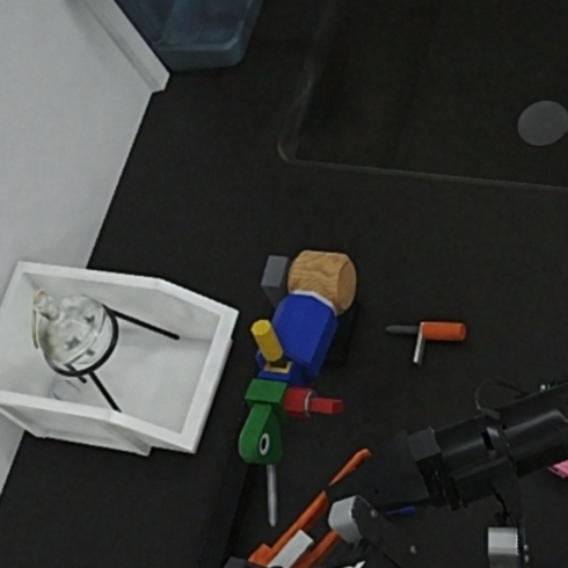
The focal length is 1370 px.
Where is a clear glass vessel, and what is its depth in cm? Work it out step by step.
Position in the image: (68, 326)
Edges: (38, 329), (110, 329)
Size in the image = 110 - 38 = 72 px
Physical size: about 6.7 cm
Distance = focal length * physical size / size in the image = 1370 * 6.7 / 72 = 127.5 cm
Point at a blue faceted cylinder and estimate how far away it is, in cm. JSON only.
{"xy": [299, 341], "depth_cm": 123.1}
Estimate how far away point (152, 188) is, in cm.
155.0
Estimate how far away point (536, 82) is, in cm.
184.0
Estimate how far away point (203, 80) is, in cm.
159.3
